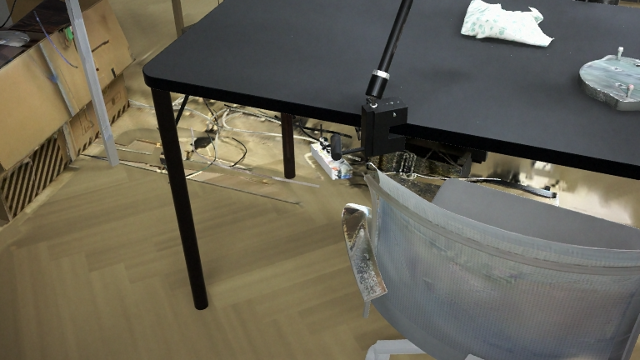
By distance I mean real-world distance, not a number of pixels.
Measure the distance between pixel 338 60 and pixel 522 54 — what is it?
0.398 m

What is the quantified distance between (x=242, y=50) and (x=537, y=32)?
25.91 inches

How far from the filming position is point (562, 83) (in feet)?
4.468

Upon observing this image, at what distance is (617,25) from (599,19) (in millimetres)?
45

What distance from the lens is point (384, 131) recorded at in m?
1.251

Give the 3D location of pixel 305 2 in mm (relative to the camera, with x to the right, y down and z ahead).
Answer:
(-37, -450, 1714)

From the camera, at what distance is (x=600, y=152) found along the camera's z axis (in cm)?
117.1

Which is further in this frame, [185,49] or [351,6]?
[351,6]

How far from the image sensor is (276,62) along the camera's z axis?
57.40 inches

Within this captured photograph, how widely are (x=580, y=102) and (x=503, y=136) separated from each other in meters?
0.206

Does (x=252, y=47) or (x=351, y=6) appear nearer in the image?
(x=252, y=47)

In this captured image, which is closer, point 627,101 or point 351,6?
point 627,101

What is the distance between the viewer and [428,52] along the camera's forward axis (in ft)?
4.864

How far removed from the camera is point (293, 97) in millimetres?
1336

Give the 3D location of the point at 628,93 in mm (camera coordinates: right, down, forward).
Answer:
(577, -161, 1268)

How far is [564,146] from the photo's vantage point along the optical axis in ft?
3.895

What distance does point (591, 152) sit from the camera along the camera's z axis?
1.172 metres
